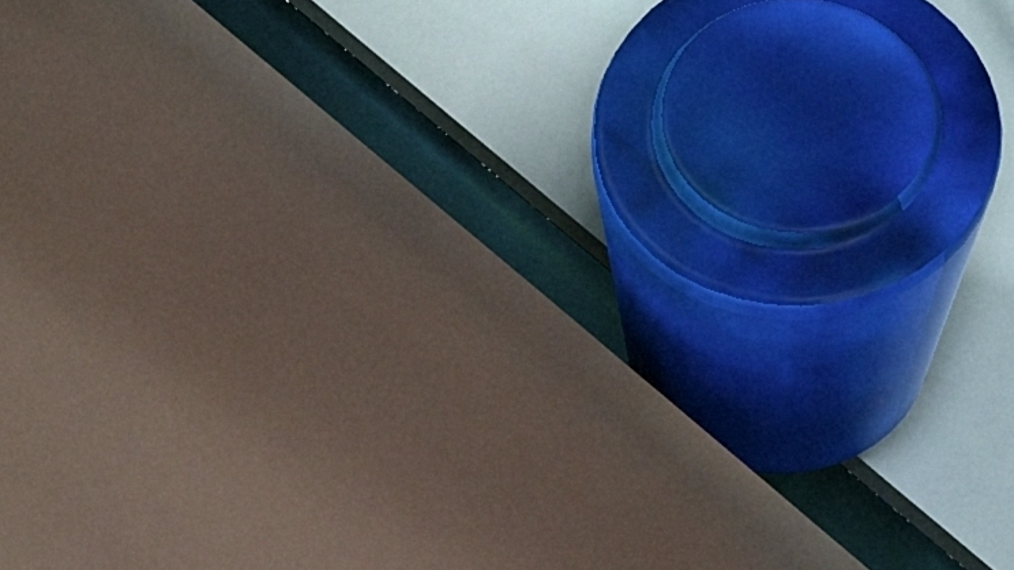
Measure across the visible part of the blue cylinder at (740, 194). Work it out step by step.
Physical size ≈ 3.4 cm
Edges: (591, 139), (962, 276)
Apparent size = √((962 - 591)² + (276 - 139)²) = 395 px
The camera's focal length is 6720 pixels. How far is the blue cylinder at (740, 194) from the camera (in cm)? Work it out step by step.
Depth = focal length · physical size / apparent size = 6720 · 3.4 / 395 = 57.8 cm
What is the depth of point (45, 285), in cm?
58.7
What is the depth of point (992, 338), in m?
0.61
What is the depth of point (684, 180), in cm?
57.6
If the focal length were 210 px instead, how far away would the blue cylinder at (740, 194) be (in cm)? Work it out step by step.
Depth = focal length · physical size / apparent size = 210 · 3.4 / 395 = 1.8 cm
